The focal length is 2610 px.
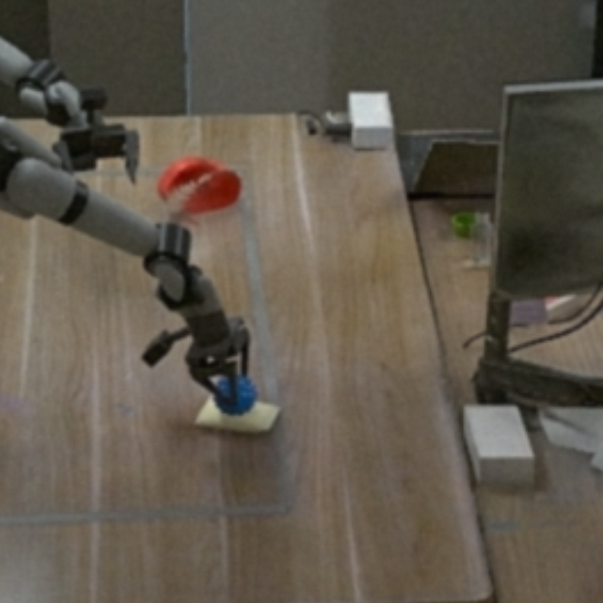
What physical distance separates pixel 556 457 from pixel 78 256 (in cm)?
90.0

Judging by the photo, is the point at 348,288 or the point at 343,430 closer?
the point at 343,430

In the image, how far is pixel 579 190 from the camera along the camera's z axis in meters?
3.763

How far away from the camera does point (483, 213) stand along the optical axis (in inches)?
165.87

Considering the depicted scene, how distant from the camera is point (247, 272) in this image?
415.6 centimetres

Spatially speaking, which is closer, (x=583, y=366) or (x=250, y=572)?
(x=250, y=572)

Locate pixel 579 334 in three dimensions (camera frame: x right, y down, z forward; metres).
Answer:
(0.432, 0.052, 4.065)

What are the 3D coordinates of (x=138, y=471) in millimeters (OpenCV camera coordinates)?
(-229, 238, 3656)

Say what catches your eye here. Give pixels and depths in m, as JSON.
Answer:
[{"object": "white box", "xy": [499, 428], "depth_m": 3.741}, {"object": "pale yellow sponge", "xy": [261, 412], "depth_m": 3.761}, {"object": "white power strip", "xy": [378, 129], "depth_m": 4.517}]

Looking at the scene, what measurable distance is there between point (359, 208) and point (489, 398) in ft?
2.024

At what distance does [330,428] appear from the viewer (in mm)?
3756

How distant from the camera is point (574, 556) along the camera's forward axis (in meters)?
3.547

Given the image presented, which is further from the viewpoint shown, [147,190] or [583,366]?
[147,190]

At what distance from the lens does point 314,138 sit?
458.1 centimetres

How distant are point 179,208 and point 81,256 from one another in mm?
225

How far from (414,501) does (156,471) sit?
36.6cm

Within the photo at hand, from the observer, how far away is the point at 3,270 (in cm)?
416.1

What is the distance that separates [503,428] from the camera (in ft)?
12.275
